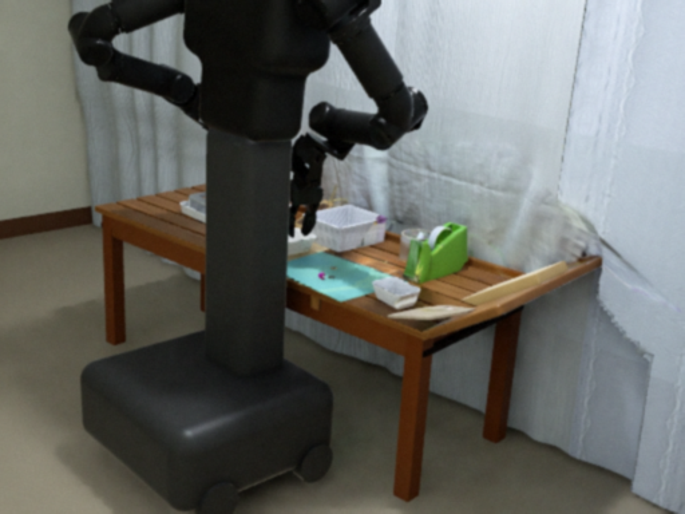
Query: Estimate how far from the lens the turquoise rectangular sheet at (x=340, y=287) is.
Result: The depth is 2.23 m.
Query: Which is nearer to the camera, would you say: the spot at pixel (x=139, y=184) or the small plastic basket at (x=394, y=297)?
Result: The small plastic basket at (x=394, y=297) is closer.
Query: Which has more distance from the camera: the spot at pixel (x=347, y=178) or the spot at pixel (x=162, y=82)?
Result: The spot at pixel (x=347, y=178) is further away.
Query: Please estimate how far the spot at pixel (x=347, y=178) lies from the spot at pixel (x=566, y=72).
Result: It comes to 0.77 m.
